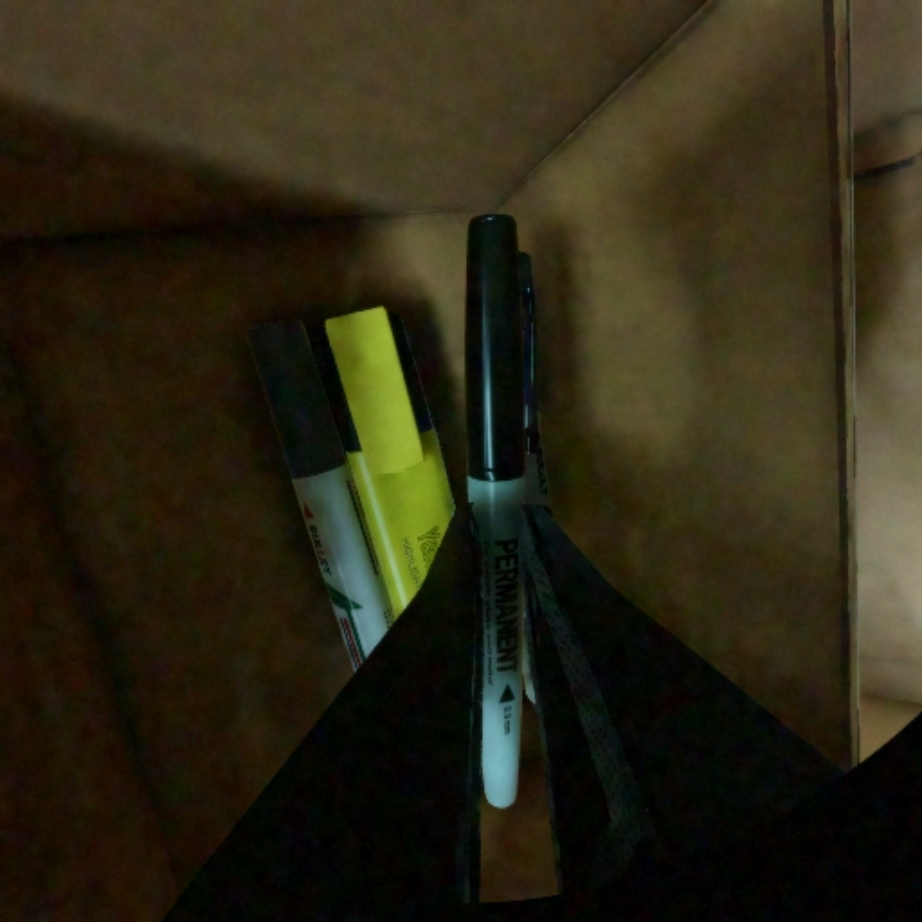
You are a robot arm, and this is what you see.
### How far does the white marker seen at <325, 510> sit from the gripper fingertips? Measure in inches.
1.8

